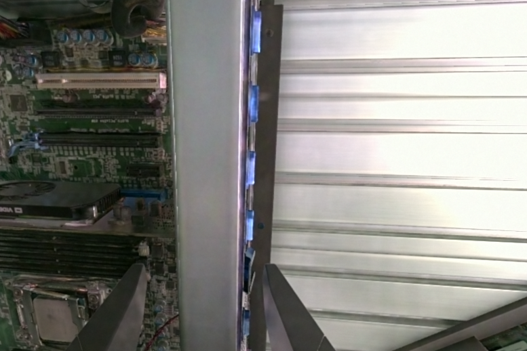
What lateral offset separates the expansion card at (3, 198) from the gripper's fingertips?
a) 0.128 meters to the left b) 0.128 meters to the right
a) 0.128 meters to the left
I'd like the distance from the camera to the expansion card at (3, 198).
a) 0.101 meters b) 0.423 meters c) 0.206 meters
c) 0.206 meters
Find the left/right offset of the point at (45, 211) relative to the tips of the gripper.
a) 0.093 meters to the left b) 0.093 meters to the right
a) 0.093 meters to the left
